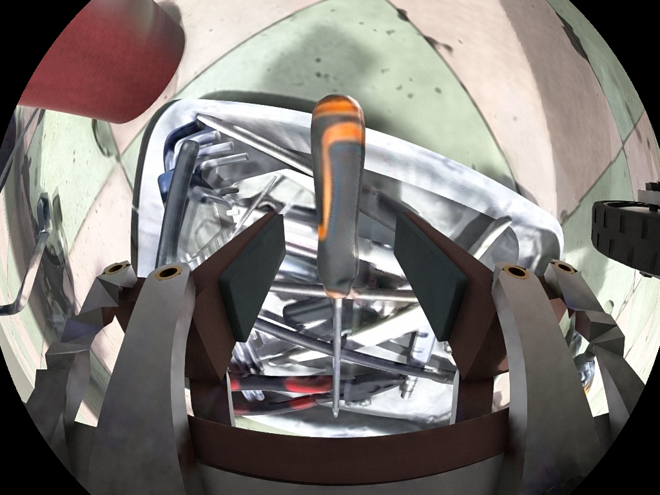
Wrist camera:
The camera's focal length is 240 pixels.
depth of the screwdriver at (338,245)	11.7 centimeters
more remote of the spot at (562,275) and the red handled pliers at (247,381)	the red handled pliers at (247,381)
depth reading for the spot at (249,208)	12.4 centimeters
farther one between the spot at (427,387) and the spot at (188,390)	the spot at (427,387)
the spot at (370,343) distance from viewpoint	16.6 centimeters
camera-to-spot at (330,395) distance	17.9 centimeters
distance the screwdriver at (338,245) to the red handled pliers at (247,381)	12.6 centimeters
